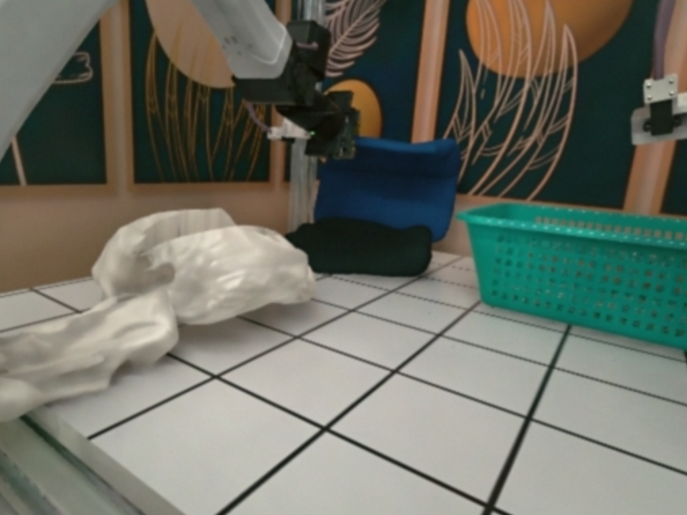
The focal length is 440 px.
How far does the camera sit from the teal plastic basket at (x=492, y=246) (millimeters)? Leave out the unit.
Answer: 505
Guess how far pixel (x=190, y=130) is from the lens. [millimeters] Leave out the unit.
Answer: 723
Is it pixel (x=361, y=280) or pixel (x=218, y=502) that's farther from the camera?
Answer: pixel (x=361, y=280)
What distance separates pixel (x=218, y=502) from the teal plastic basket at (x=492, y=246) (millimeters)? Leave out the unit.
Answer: 392
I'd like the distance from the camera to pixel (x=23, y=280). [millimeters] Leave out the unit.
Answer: 547
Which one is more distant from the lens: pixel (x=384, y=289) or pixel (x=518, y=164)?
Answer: pixel (x=518, y=164)
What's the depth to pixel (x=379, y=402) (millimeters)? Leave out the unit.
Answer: 314
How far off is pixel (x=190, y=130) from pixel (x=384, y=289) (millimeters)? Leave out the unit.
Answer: 425
